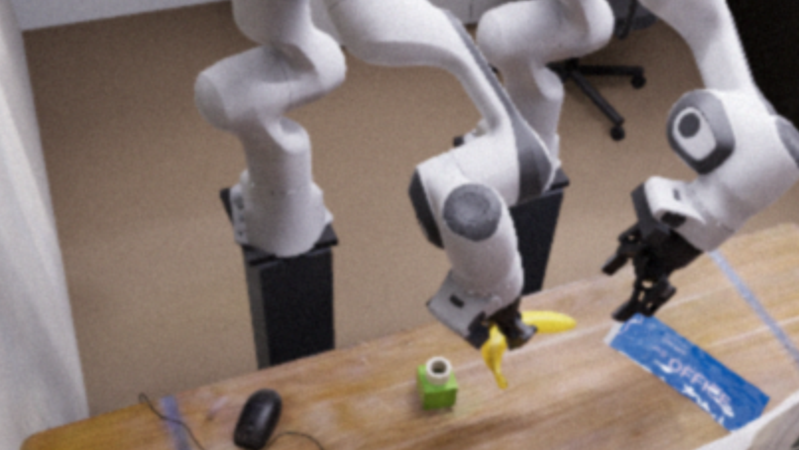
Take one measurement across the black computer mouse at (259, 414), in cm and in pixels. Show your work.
Physical span ≈ 10.7 cm
Endpoints: (243, 447), (273, 388)
Span in pixels = √((273 - 243)² + (447 - 388)²) = 66 px
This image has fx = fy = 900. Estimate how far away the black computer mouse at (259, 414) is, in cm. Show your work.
Distance = focal length · physical span / span in pixels = 900 · 10.7 / 66 = 145.9 cm
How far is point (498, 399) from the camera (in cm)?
148.8
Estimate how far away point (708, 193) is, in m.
1.152
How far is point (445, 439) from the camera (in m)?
1.429
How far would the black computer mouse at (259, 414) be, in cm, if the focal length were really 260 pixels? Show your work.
Distance = focal length · physical span / span in pixels = 260 · 10.7 / 66 = 42.2 cm
